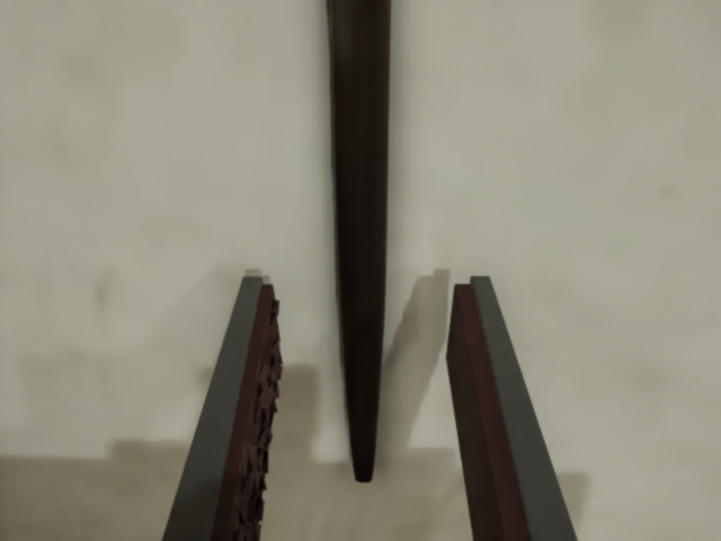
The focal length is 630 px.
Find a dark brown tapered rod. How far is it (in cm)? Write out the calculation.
Location: (355, 189)
Endpoints: (337, 241), (387, 241)
Span in the image = 387 - 337 = 50 px
True span: about 1.0 cm
Depth = focal length * true span / span in the image = 630 * 1.0 / 50 = 12.6 cm
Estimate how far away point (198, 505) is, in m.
0.078
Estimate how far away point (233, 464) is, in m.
0.083
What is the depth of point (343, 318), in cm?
13.9
